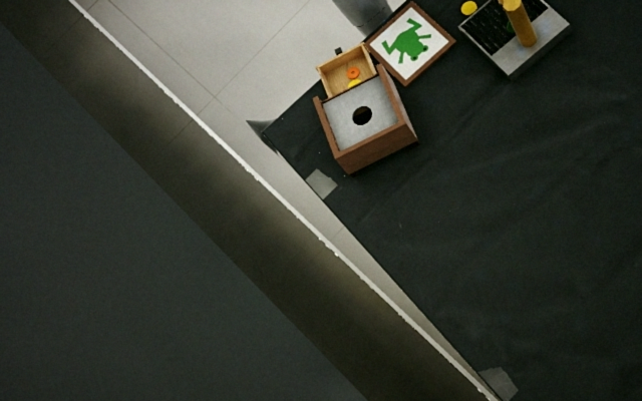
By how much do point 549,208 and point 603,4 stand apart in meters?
0.41

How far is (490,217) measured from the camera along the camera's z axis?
2.13 metres

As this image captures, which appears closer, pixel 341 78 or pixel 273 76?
pixel 341 78

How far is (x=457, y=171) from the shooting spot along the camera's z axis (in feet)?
7.19

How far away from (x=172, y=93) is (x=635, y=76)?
1.60 m

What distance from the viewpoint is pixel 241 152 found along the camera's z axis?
3336 millimetres

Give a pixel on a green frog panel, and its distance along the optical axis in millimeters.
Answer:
(405, 61), 2325 millimeters

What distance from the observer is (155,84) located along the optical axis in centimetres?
354.9

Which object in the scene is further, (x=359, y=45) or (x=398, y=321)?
(x=398, y=321)

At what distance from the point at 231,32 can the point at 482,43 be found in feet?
4.51

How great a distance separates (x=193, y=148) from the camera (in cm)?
340.3

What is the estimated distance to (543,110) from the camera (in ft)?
7.14

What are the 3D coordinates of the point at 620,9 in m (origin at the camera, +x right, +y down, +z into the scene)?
(0.541, -0.345, 2.200)

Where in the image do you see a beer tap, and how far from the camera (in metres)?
(548, 32), 2.208 metres

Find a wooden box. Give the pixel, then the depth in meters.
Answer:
(386, 135), 2.183 meters

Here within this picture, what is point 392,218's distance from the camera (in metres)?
2.20

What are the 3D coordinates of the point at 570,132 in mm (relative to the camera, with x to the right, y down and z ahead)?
(437, -119, 2137)

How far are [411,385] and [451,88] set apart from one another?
88.8 cm

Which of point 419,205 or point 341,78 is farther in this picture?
point 341,78

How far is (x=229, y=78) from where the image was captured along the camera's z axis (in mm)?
3457
